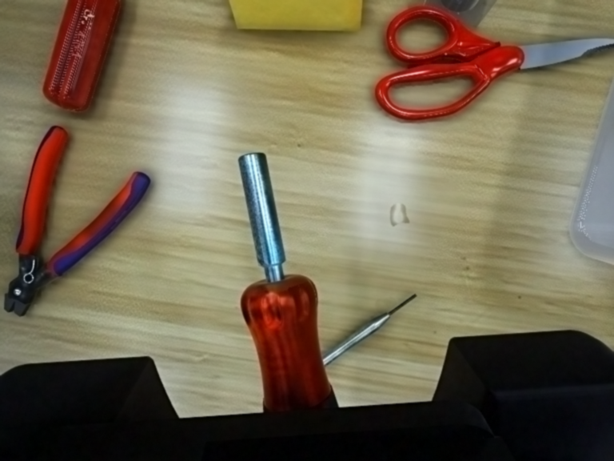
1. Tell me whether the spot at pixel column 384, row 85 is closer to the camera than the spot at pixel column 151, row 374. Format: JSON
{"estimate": false}
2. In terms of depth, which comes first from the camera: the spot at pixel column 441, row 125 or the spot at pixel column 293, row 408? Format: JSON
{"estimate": "spot at pixel column 293, row 408"}
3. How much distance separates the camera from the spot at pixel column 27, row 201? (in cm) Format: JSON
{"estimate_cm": 24.8}
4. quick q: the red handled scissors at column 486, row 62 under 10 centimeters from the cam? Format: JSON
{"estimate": false}
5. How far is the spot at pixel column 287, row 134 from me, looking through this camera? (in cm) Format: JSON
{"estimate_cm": 25.4}
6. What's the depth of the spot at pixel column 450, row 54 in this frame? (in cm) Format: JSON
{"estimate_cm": 24.4}
